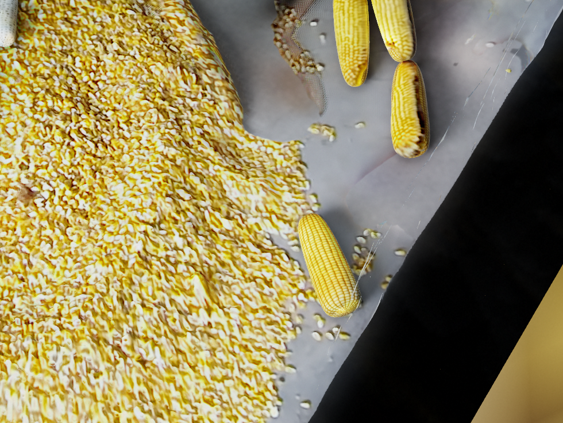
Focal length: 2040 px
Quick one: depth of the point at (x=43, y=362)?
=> ~2.70 m.
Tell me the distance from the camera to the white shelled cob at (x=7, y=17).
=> ~2.93 m.
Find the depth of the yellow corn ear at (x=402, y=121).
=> ~2.98 m.
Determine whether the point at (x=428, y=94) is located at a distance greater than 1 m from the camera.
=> Yes.
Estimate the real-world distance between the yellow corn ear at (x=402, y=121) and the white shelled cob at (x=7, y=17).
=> ~0.59 m.
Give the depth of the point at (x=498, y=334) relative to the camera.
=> ~2.88 m.
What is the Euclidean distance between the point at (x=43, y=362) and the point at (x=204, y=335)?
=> ~0.24 m.
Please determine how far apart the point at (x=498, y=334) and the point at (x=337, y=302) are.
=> ~0.24 m.
